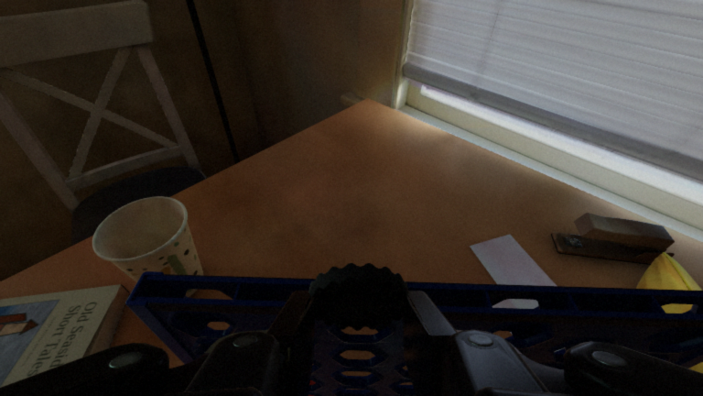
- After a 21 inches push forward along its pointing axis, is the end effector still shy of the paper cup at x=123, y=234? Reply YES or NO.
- NO
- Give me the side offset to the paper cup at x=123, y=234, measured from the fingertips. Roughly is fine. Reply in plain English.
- Approximately 10 inches left.
